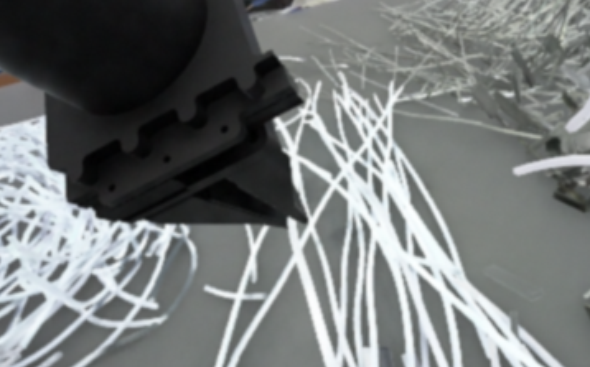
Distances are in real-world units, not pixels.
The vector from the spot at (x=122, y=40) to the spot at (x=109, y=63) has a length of 7mm.
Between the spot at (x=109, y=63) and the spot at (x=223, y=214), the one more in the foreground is the spot at (x=109, y=63).
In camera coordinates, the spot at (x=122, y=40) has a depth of 100mm.
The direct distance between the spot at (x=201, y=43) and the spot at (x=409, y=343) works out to 174mm.
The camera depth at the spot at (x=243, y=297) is 272mm.
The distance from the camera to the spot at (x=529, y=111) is 292mm.
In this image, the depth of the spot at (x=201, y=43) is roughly 117mm.
